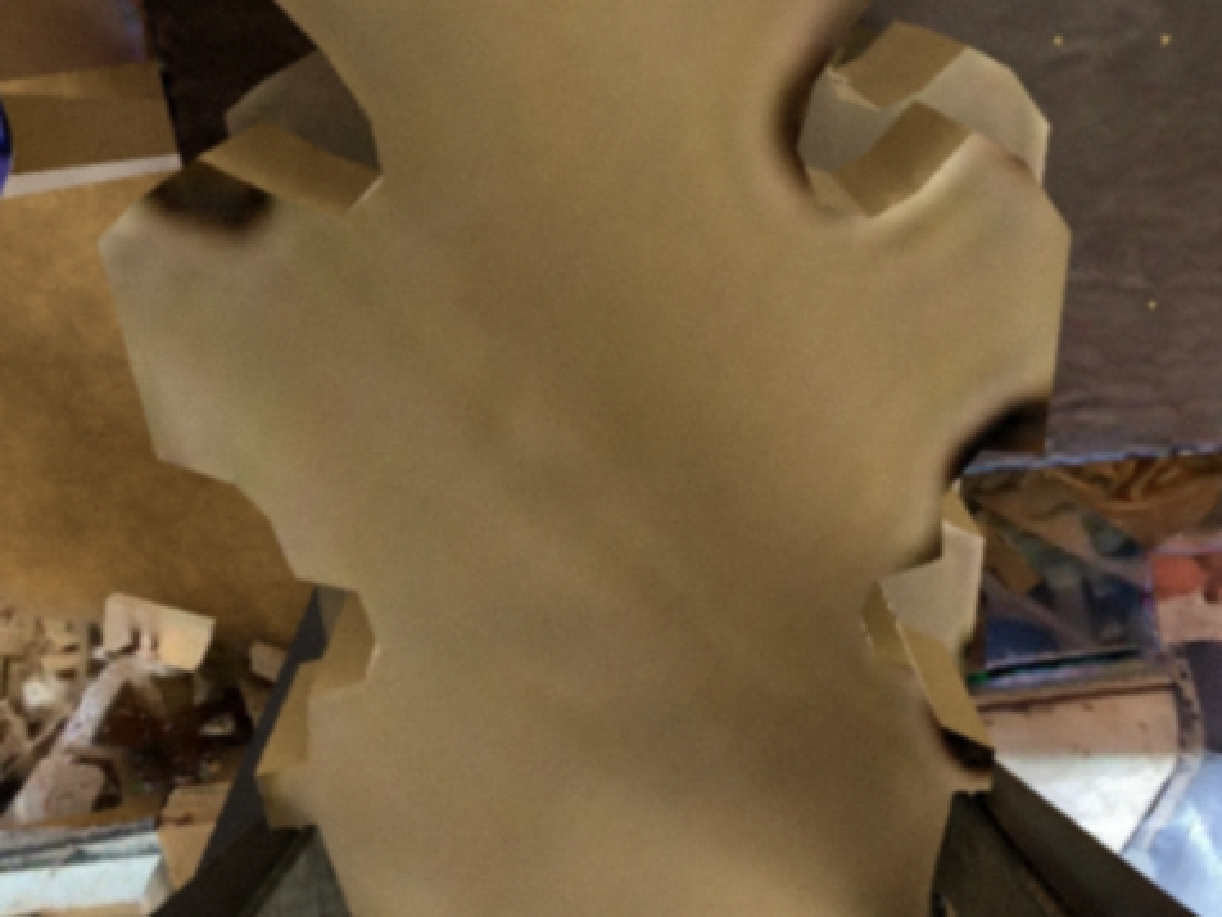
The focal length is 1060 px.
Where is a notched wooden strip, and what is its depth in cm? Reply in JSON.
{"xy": [589, 663], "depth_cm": 7.7}
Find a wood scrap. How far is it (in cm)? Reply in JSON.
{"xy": [91, 707], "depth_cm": 85.7}
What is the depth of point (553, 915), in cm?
8.7
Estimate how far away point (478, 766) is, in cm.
8.1
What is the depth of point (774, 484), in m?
0.072
